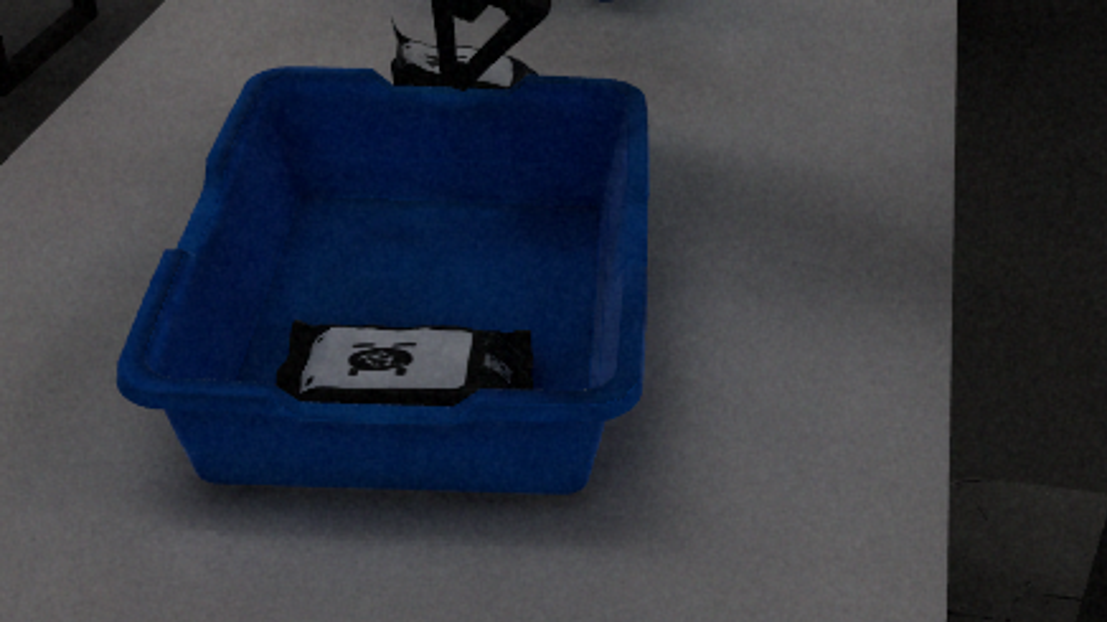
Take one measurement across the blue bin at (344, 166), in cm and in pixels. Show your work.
Physical size ≈ 24.0 cm
Opposite edges: (155, 271), (647, 289)
Size in the image = sqrt((647 - 155)^2 + (289 - 271)^2) = 492 px
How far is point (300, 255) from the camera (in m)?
0.91
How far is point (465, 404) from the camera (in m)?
0.69
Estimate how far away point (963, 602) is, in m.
1.41
